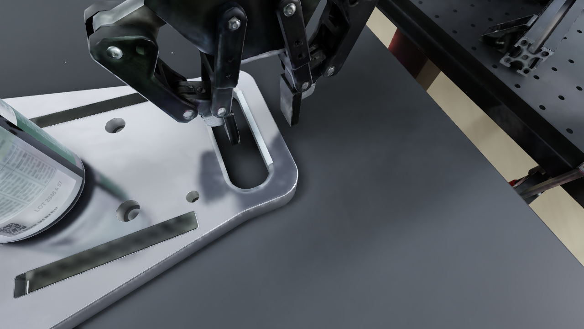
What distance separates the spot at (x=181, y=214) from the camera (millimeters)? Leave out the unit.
159
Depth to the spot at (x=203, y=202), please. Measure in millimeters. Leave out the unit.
163
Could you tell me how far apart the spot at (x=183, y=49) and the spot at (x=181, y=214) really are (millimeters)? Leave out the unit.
182
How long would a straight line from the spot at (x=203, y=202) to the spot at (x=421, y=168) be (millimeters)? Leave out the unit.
170
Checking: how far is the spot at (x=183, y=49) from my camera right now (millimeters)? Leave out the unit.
257
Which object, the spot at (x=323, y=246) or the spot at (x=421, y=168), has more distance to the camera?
spot at (x=421, y=168)
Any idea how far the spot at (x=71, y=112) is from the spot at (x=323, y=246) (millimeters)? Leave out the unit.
209
